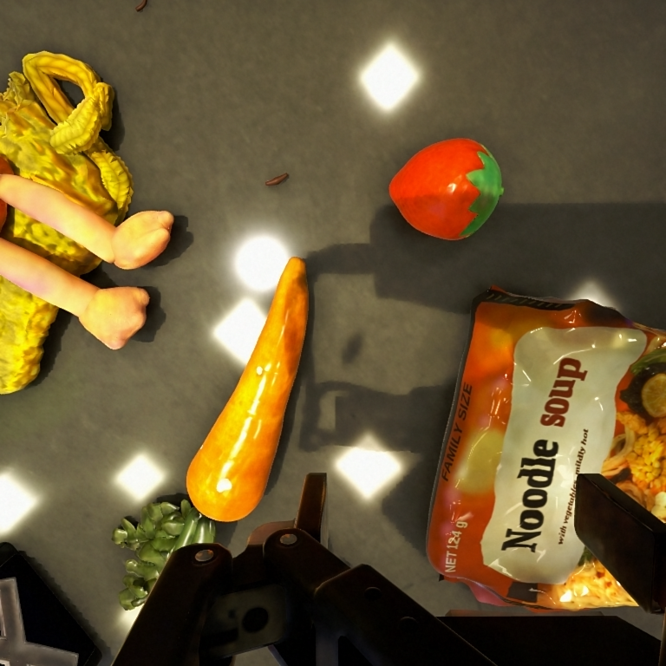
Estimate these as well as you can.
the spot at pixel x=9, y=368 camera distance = 9 inches
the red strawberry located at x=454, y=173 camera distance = 7 inches
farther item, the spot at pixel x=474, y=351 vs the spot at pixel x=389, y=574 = the spot at pixel x=389, y=574
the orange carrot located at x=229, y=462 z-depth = 9 inches
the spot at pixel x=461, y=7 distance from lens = 9 inches
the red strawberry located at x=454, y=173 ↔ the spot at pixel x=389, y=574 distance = 9 inches
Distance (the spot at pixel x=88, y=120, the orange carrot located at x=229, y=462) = 7 inches
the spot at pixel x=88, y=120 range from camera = 8 inches
